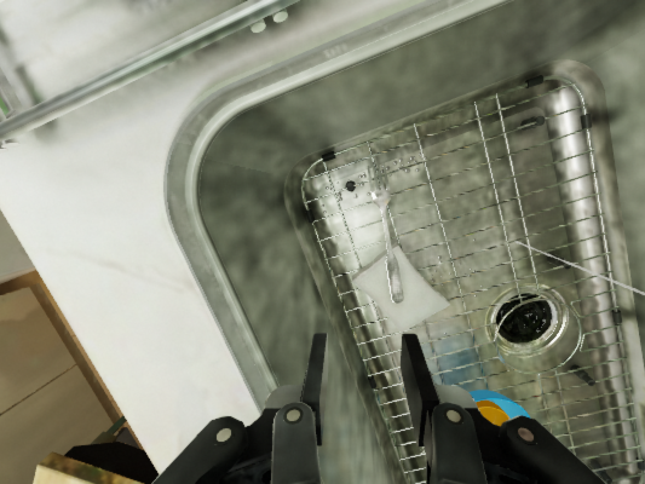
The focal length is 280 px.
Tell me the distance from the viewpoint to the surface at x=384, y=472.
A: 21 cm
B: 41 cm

B

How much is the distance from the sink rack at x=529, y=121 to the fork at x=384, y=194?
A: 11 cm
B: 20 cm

B

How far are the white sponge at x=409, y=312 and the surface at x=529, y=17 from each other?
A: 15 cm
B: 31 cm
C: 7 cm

B

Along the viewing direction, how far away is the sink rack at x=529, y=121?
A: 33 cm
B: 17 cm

A

